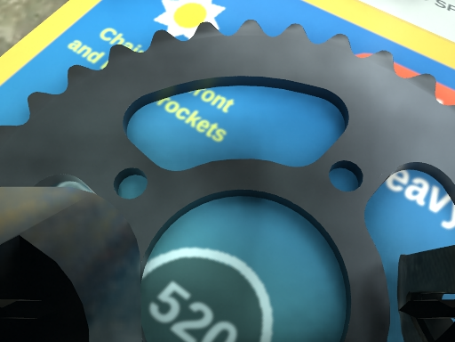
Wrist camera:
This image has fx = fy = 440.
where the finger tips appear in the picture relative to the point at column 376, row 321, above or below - Above
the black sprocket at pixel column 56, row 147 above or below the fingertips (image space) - Above
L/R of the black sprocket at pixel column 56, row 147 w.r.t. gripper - Left
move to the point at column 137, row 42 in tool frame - Left: 2.8 cm, up: 7.0 cm, forward: 6.0 cm
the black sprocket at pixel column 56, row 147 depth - 14.1 cm
